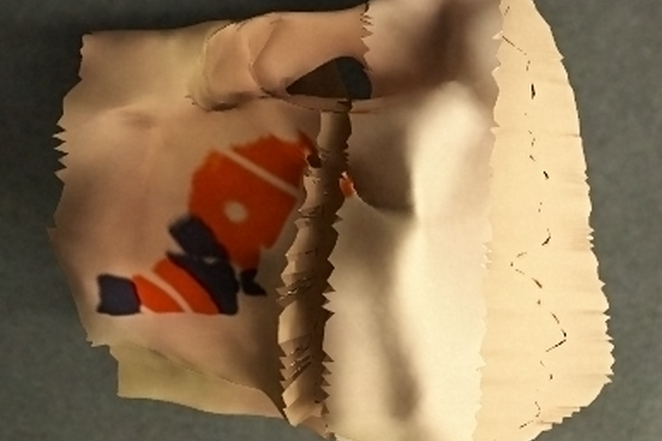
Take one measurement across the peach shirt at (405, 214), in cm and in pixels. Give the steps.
Real size: about 21.8 cm
Endpoints: (87, 336), (581, 147)
Size in pixels = sqrt((581 - 87)^2 + (336 - 147)^2) = 529 px
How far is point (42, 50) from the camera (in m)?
0.352
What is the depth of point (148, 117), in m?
0.236
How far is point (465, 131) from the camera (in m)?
0.219
